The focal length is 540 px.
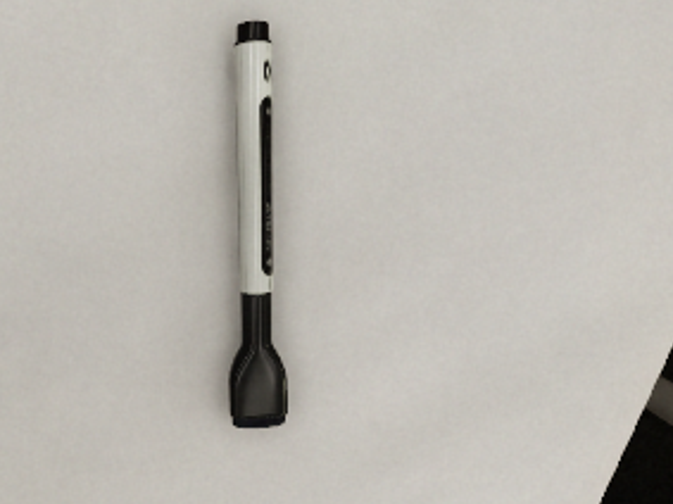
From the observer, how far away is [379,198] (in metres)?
0.189

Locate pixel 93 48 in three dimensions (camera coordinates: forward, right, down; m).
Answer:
(0.161, -0.074, -0.058)

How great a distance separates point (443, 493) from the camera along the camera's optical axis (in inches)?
8.26

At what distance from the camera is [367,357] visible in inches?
7.67

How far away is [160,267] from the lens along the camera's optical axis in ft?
0.563

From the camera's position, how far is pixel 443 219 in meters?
0.196

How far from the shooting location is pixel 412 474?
20.5cm

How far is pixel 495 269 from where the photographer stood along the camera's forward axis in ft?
0.666

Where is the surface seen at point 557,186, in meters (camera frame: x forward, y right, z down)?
(0.205, 0.063, -0.016)

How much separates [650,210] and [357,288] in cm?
9.6

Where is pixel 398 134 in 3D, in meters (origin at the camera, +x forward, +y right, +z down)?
(0.189, 0.013, -0.033)

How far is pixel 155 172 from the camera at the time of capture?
0.553 feet

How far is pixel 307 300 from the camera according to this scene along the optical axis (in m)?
0.187
